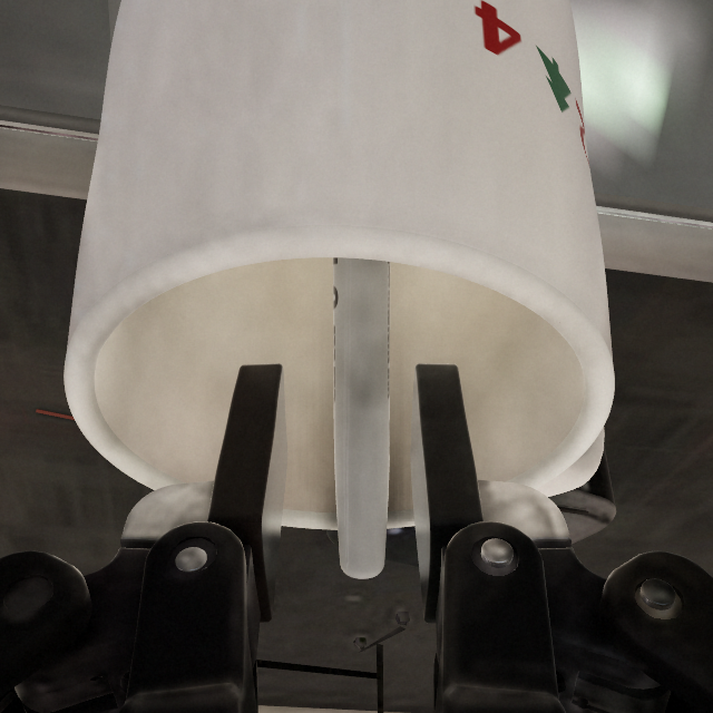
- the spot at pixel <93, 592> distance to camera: 10.4 cm
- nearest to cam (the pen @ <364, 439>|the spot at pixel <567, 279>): the spot at pixel <567, 279>
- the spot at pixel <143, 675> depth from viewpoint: 8.9 cm
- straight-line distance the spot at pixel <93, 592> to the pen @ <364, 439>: 6.6 cm
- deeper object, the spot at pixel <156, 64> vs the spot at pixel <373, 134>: the spot at pixel <156, 64>
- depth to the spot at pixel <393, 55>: 11.8 cm
